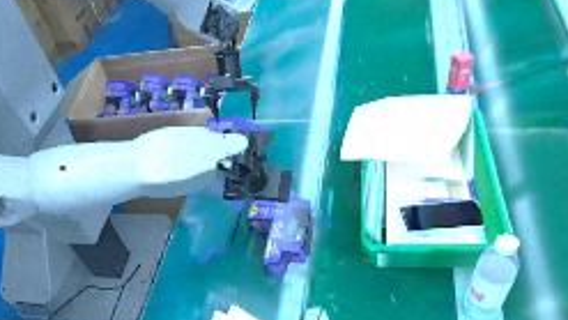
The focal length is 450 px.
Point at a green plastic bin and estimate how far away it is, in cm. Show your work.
Pixel: (380, 206)
Endpoints: (361, 216), (498, 180)
Size in pixels = √((498 − 361)² + (216 − 180)²) = 142 px
Real size ≈ 28.5 cm
Depth = focal length × real size ÷ size in pixels = 450 × 28.5 ÷ 142 = 90.3 cm
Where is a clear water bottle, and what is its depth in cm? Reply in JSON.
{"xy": [504, 252], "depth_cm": 69.8}
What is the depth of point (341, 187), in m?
1.12
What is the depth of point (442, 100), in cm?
109.0
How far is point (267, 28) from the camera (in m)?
1.66
